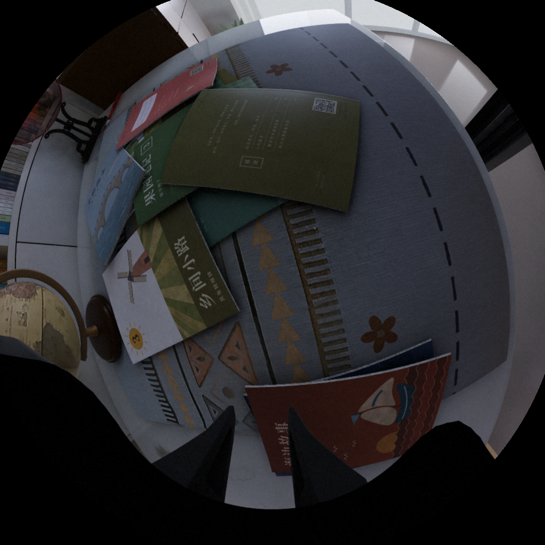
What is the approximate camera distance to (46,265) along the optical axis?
233 millimetres

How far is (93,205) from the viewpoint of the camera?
0.901 feet

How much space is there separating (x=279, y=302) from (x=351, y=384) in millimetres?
113

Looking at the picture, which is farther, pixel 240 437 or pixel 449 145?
pixel 240 437

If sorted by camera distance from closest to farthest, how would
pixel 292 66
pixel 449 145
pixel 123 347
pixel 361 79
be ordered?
pixel 449 145, pixel 361 79, pixel 292 66, pixel 123 347

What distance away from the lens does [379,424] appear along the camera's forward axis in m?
0.161

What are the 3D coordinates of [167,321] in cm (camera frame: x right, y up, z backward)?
(-13.8, -6.4, -23.2)

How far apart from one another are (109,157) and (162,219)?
26.1 cm

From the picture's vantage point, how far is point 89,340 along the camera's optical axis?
307 millimetres

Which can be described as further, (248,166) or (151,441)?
(151,441)

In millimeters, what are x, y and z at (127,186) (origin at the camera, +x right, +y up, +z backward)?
(-216, 128, -224)

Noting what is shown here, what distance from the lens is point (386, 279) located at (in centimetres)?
18.0

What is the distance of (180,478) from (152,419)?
0.365 m

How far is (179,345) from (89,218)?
1.070 ft

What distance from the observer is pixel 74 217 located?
319mm

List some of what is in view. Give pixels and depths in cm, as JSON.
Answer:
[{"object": "olive green book", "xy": [241, 153], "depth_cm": 19.3}, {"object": "black fan stand", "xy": [84, 154], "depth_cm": 30.5}, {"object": "windmill book", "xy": [145, 286], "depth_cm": 24.1}, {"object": "pink book", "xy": [196, 83], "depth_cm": 21.6}]

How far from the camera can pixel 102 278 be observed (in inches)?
11.00

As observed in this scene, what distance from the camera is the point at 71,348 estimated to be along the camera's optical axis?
16.6cm
